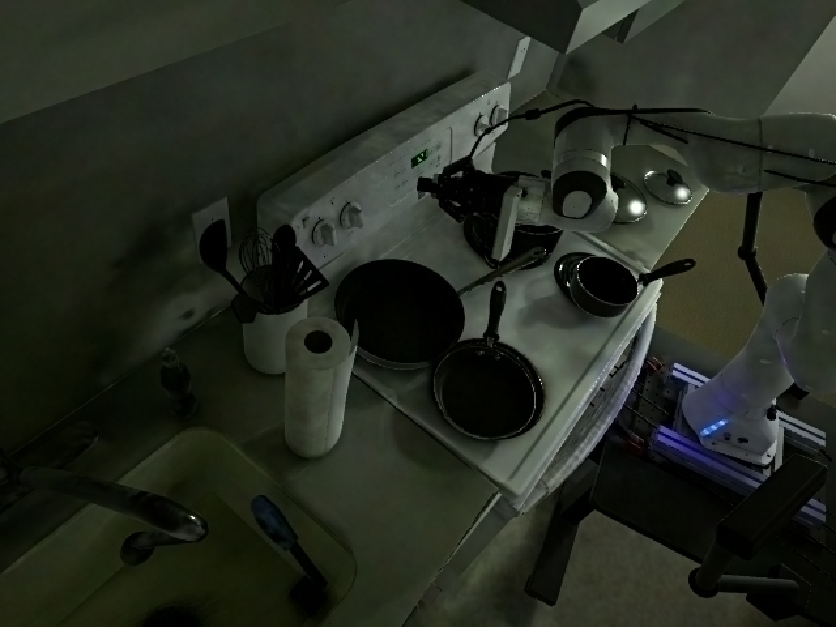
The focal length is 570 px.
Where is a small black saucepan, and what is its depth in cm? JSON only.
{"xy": [601, 285], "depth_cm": 139.6}
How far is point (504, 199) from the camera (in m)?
0.96
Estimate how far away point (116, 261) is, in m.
0.87
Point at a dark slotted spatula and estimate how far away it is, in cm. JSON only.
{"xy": [315, 276], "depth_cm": 90.0}
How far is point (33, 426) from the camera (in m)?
0.93
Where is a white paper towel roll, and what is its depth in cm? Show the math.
Pixel: (323, 354)
Edges: (284, 385), (347, 389)
Apparent span = √((347 - 284)² + (389 - 385)²) = 63 px
Actual span ≈ 9.4 cm
Distance from the camera = focal length · actual span / apparent span = 570 · 9.4 / 63 = 85.0 cm
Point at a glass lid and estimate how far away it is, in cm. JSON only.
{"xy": [656, 183], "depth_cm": 169.4}
